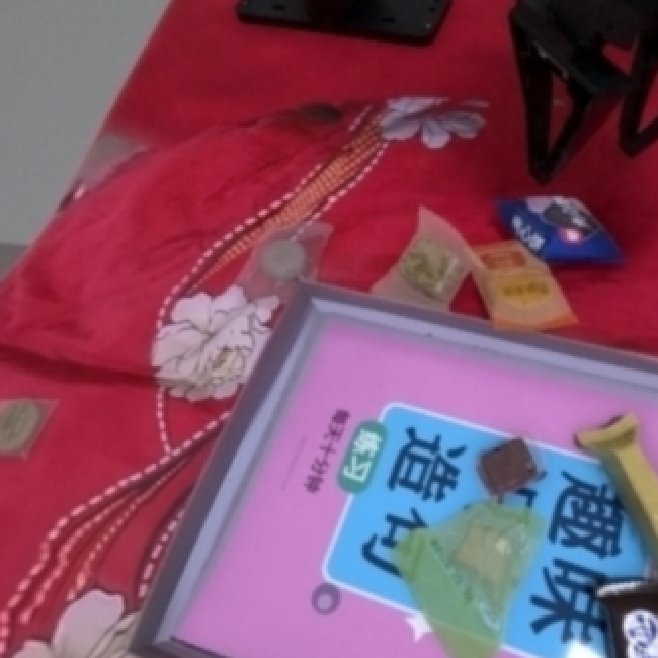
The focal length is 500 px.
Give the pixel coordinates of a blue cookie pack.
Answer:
[533,221]

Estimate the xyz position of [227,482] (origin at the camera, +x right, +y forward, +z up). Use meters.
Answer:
(-0.059, 0.314, -0.095)

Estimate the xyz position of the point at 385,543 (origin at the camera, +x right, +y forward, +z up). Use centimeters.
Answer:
(3.2, 27.3, -12.2)

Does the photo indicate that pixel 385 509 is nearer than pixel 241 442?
Yes

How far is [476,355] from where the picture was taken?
316 mm

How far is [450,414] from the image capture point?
0.981 feet

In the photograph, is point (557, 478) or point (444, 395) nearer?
point (557, 478)

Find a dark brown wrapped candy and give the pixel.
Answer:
(515,456)

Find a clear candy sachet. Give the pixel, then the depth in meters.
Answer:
[262,276], 0.368 meters

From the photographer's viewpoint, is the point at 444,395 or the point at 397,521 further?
the point at 444,395

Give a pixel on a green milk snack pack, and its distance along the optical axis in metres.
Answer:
(482, 588), 0.236 metres

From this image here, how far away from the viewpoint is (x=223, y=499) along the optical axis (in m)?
0.31

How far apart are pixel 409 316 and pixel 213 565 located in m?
0.19

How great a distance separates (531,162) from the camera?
28.1 centimetres

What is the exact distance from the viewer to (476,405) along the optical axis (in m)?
0.30

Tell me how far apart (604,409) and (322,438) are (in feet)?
0.57

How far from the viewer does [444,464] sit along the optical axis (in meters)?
0.28

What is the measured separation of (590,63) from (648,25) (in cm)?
2.8

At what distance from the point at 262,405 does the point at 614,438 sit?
0.700 ft

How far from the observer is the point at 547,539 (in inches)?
9.75

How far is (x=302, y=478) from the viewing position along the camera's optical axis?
12.07 inches
